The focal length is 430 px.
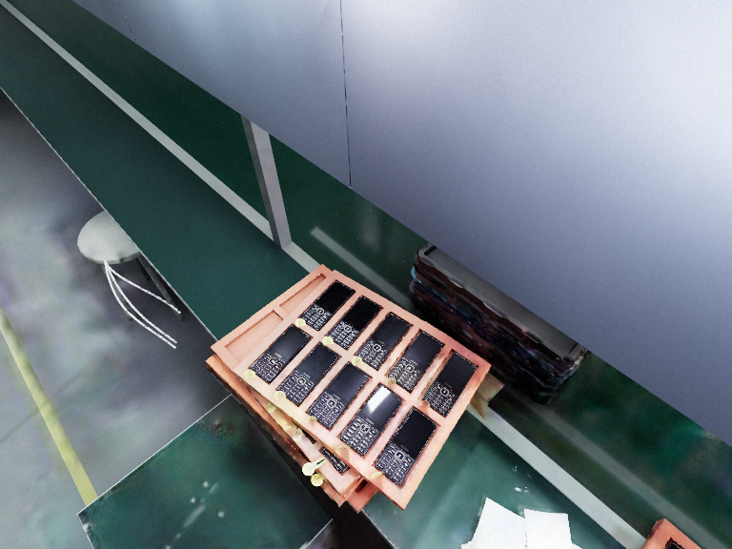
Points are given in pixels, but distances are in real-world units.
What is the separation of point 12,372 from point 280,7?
2095mm

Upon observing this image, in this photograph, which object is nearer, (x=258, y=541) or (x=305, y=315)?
(x=305, y=315)

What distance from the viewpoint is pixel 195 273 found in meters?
1.18

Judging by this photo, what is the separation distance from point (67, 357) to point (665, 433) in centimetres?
215.3

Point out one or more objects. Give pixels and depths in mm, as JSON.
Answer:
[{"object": "phone", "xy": [361, 314], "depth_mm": 929}, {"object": "orange tray", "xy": [356, 460], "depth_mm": 741}]

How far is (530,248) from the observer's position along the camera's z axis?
374 millimetres

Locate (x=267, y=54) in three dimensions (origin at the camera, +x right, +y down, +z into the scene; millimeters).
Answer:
(-117, -260, 506)

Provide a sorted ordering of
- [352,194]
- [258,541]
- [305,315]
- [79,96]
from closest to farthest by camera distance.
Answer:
[305,315] → [258,541] → [352,194] → [79,96]

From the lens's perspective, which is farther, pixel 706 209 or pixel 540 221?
pixel 540 221

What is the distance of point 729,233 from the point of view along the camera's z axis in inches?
9.95

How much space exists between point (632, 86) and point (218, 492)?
4.001 feet

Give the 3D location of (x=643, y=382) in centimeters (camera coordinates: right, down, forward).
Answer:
(23.7, 9.2, 36.5)

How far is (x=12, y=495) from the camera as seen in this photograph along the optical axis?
59.85 inches

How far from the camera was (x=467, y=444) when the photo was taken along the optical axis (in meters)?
0.88

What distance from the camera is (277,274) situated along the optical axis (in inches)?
46.02

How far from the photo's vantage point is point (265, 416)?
84.4 cm

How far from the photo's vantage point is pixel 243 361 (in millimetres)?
865

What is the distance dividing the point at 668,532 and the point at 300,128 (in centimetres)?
91.3
